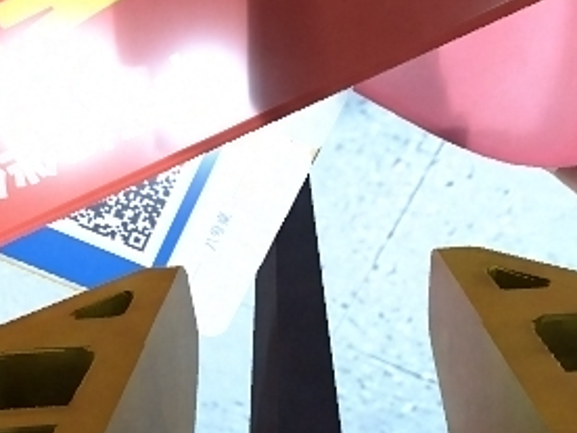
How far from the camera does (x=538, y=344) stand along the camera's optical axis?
0.07 meters

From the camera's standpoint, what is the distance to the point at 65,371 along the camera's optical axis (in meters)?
0.08

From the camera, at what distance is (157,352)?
0.08 m

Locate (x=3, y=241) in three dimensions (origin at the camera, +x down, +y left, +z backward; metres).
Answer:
(0.006, 0.065, -0.188)

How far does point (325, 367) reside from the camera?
0.55m

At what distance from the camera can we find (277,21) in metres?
0.17

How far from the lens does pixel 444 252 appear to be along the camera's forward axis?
0.09 metres

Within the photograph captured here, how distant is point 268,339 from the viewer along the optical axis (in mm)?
573

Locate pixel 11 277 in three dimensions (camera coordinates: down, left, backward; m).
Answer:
(0.085, 0.394, -1.170)

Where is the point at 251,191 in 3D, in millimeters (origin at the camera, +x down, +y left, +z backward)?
(-10, 15, -333)

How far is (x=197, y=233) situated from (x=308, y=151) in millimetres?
58

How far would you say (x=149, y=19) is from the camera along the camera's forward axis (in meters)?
0.17

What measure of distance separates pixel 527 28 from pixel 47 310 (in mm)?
581

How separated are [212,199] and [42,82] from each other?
16.4cm

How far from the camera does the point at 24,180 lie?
182 mm
